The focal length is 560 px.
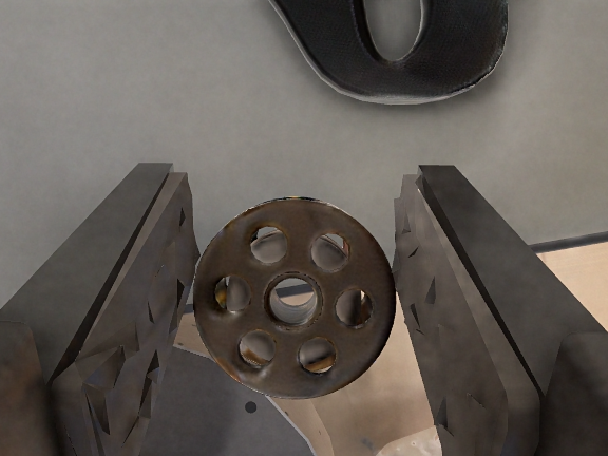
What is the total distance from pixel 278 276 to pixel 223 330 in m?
0.010

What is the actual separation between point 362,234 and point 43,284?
39 mm

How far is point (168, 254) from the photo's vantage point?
0.184 ft

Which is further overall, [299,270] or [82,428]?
[299,270]

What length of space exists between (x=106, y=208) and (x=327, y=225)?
0.027m

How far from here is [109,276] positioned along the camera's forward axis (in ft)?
0.149

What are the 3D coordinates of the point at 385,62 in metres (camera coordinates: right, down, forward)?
(0.017, -0.035, 0.119)

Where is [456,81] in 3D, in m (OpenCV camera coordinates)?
(0.032, -0.031, 0.119)

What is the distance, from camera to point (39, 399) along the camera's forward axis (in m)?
0.033

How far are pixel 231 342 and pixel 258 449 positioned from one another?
55.5 centimetres

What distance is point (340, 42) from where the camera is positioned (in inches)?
4.64

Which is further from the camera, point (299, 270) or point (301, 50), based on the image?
point (301, 50)

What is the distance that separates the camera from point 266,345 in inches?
2.85

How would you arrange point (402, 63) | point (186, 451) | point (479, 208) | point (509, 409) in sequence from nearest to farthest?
point (509, 409), point (479, 208), point (402, 63), point (186, 451)

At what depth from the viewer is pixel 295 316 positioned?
0.248 ft

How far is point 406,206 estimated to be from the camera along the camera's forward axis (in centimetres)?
6.6

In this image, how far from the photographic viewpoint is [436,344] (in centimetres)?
5.1

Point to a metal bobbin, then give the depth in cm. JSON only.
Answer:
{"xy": [320, 326], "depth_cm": 7.2}
